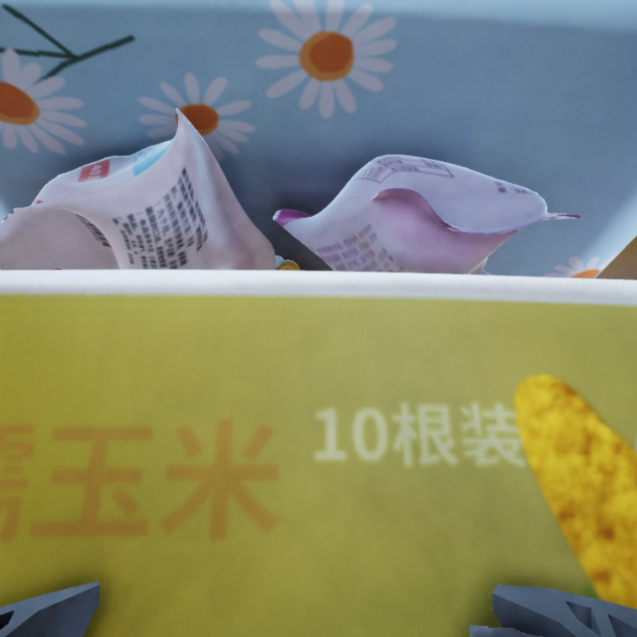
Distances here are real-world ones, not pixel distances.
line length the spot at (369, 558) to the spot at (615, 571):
0.053 meters
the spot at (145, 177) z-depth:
0.215 meters
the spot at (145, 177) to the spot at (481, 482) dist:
0.163 meters
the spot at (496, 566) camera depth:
0.120 meters
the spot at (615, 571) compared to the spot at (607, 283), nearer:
the spot at (615, 571)
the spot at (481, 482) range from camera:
0.128 meters
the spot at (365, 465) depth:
0.128 meters
